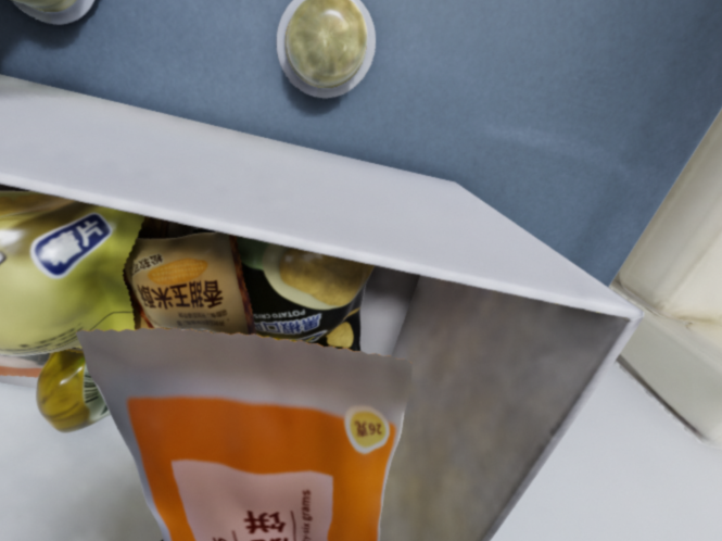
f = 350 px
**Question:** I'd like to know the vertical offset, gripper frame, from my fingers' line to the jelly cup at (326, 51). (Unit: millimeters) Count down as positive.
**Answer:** -169

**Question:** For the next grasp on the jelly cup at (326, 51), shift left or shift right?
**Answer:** right

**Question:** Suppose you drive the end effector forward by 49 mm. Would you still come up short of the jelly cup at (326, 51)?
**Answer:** No

